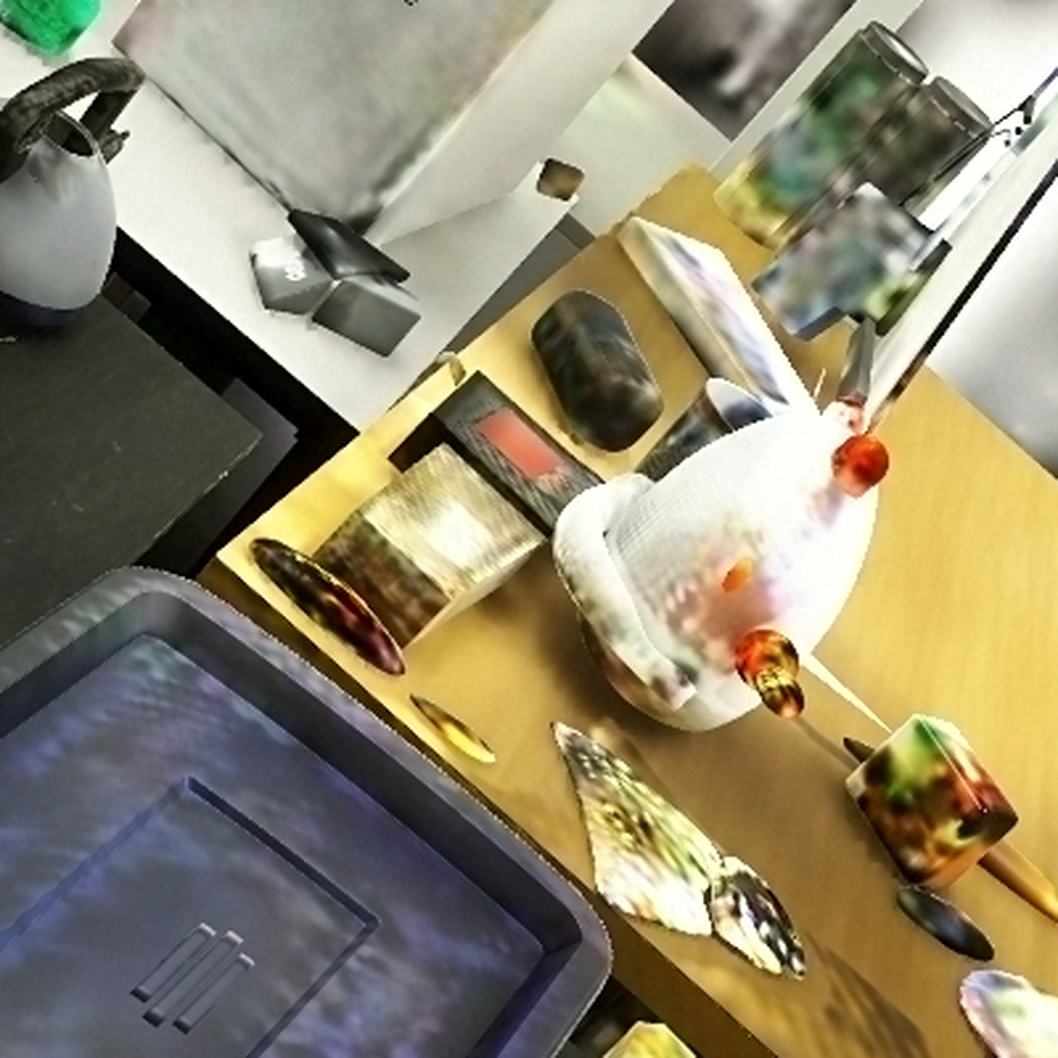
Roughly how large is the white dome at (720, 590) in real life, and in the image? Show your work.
True span: about 18.2 cm
Edge pixels: (584, 644), (869, 532)
Span in the image = sqrt((869 - 584)^2 + (644 - 532)^2) = 306 px
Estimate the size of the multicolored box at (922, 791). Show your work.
True span: about 9.8 cm
Edge pixels: (886, 740), (974, 864)
Span in the image = sqrt((974 - 886)^2 + (864 - 740)^2) = 152 px
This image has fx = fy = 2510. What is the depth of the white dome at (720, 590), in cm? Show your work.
Depth = focal length * true span / span in the image = 2510 * 18.2 / 306 = 149.3 cm
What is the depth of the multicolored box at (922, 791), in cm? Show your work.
Depth = focal length * true span / span in the image = 2510 * 9.8 / 152 = 161.8 cm
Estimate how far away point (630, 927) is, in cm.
133.9
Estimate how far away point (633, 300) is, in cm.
209.5
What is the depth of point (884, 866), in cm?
161.1
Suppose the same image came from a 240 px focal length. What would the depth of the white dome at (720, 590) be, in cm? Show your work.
Depth = focal length * true span / span in the image = 240 * 18.2 / 306 = 14.3 cm
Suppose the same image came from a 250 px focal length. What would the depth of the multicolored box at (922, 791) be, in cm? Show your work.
Depth = focal length * true span / span in the image = 250 * 9.8 / 152 = 16.1 cm
